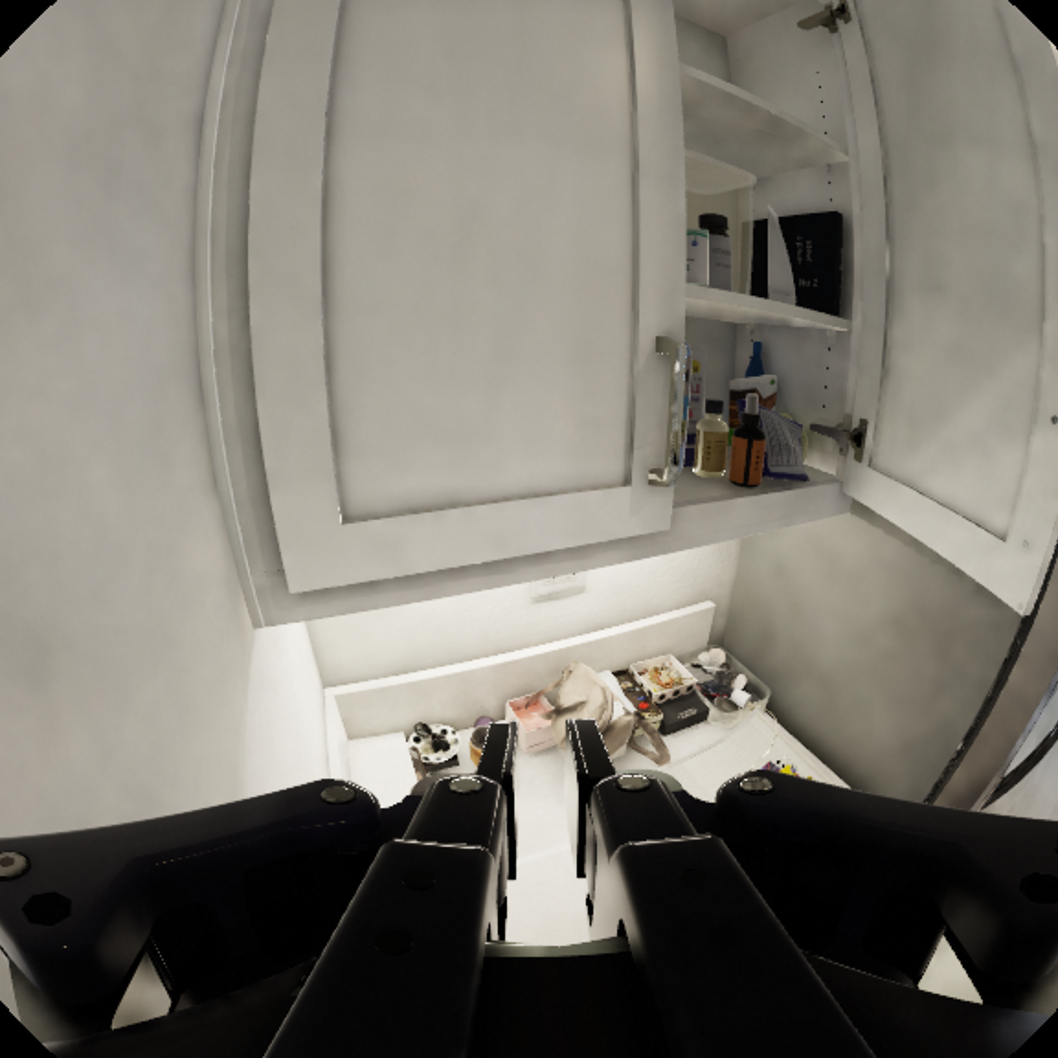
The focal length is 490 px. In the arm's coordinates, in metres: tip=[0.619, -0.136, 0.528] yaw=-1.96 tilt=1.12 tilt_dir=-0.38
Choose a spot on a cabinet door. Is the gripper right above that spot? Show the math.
Cabinet door: pixel (555, 259)
Where the gripper would land: (534, 1054)
Offset right in the image ≈ 0.016 m
Offset up in the image ≈ 0.354 m
Image right, in the arm's axes = (cos(yaw), sin(yaw)) = (cos(-1.96), sin(-1.96)) = (-0.379, -0.925)
Image up, in the arm's axes = (-sin(yaw), cos(yaw)) = (0.925, -0.379)
Move = offset right * image right + offset up * image up = 0.016 * (-0.379, -0.925) + 0.354 * (0.925, -0.379) = (0.321, -0.149) m
New position = tip + move = (0.619, -0.136) + (0.321, -0.149) = (0.940, -0.285) m
Distance to move = sqrt(0.321^2 + (-0.149)^2) = 0.354 m
Lined up (within 0.02 m)? 0.354 >= 0.02, so no
